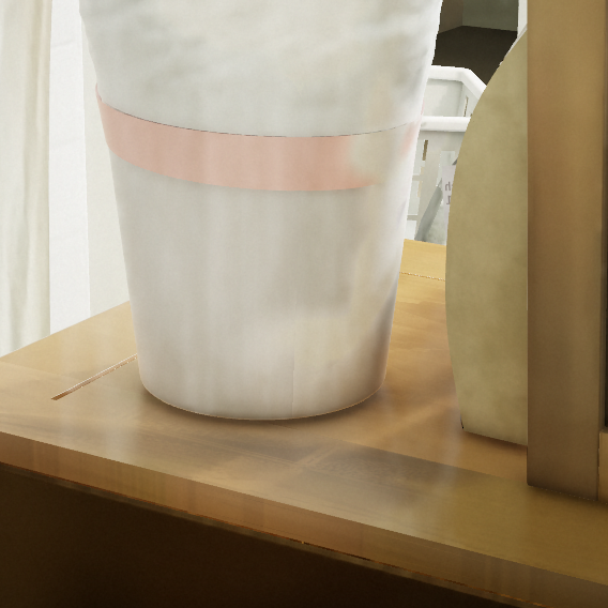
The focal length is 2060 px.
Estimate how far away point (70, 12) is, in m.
2.30
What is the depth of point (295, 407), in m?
1.25
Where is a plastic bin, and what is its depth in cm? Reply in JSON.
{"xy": [277, 323], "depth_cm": 122.6}
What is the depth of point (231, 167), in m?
1.18
